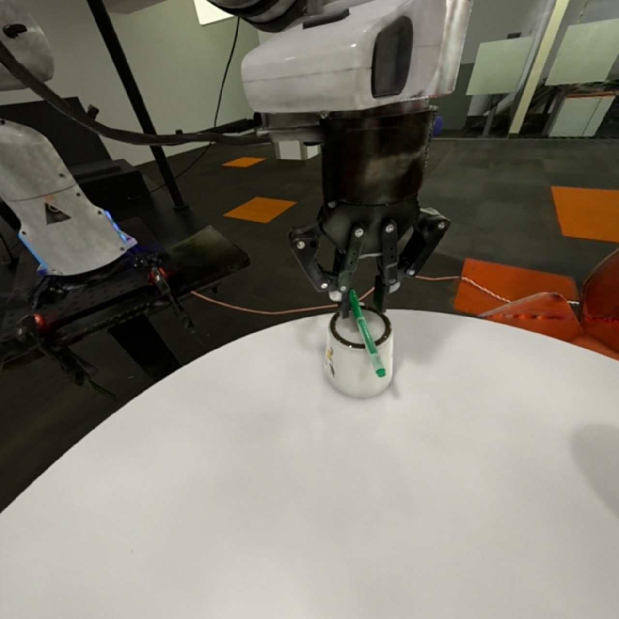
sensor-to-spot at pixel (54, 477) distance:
29.4 cm
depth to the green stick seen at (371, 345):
26.9 cm
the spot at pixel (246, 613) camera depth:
20.4 cm
